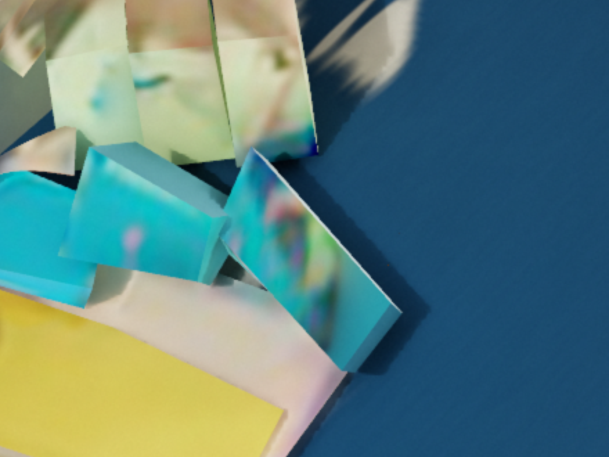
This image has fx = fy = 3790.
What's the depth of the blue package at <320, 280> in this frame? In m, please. 1.85
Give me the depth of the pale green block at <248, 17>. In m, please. 1.91
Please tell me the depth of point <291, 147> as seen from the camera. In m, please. 1.95
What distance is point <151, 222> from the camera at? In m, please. 1.85
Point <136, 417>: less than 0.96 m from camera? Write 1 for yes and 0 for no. 0
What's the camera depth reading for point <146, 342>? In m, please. 1.86
